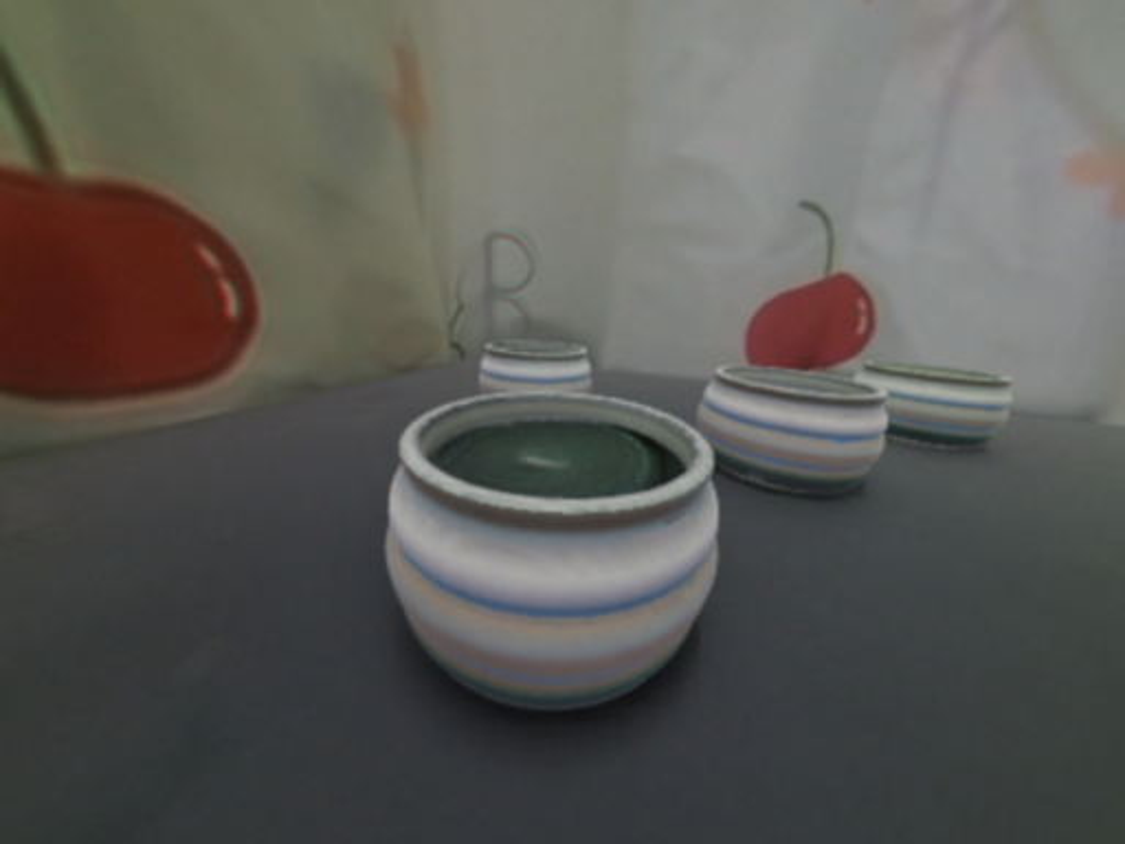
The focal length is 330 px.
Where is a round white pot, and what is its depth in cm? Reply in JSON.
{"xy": [572, 557], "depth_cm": 4.0}
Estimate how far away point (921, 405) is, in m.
0.169
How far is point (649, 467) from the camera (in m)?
0.067
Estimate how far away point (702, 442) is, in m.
0.062
